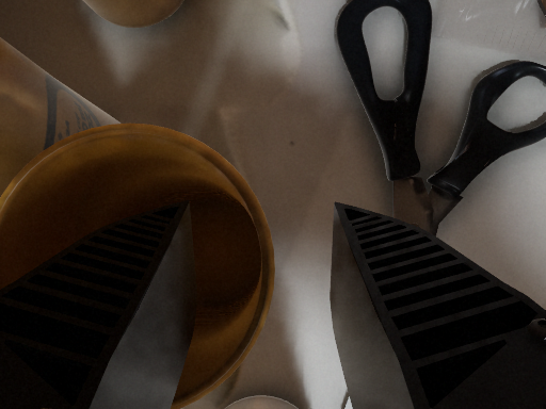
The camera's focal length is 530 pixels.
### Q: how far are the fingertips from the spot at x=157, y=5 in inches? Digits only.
6.8

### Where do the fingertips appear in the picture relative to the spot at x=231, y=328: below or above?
Above

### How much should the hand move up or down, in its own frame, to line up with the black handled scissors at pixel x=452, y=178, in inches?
down 1.3

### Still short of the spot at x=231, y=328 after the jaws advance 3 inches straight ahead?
No

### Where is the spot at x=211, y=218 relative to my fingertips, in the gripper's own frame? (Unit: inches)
left 1.1, down 2.1, forward 5.0

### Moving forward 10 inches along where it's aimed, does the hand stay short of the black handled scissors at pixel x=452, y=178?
No

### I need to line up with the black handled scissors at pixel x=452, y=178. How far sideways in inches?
right 3.3

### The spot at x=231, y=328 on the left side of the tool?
Yes

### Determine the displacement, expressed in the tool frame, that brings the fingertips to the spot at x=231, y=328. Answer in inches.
left 0.4, down 1.7, forward 1.3

